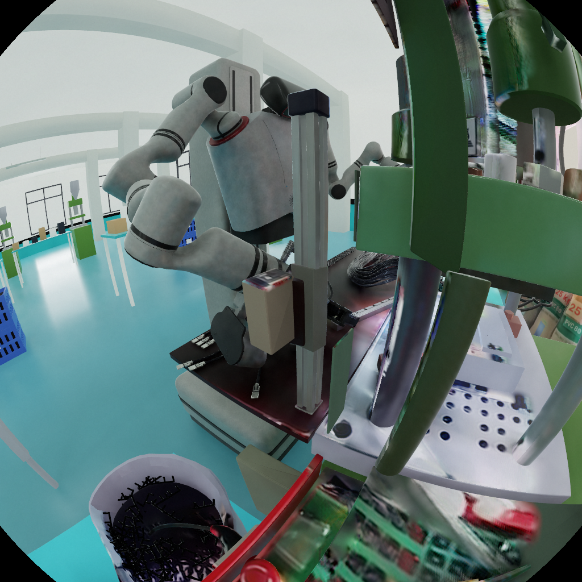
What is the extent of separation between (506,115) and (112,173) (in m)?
0.482

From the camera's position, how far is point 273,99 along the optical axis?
0.485 metres

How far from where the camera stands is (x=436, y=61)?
8.3cm

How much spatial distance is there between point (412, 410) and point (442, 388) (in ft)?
0.091

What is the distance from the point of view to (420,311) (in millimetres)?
185

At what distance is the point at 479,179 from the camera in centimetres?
11.2

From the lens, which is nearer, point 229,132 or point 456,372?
point 456,372

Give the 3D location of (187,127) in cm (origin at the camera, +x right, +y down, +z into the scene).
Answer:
(-18.8, -29.9, 37.8)

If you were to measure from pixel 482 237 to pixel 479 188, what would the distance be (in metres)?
0.030

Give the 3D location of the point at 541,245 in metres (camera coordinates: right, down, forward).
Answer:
(0.152, -0.027, 0.102)

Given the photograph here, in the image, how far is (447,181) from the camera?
109mm

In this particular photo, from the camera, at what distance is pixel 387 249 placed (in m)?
0.168

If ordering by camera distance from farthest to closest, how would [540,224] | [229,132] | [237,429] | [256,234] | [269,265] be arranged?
[237,429] → [256,234] → [229,132] → [269,265] → [540,224]

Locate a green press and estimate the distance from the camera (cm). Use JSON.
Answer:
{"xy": [474, 74], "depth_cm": 17.3}

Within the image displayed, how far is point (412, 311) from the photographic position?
0.187 metres

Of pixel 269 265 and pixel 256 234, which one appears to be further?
pixel 256 234

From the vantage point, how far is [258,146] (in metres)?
0.515

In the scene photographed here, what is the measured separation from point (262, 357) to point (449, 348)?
8.38 inches
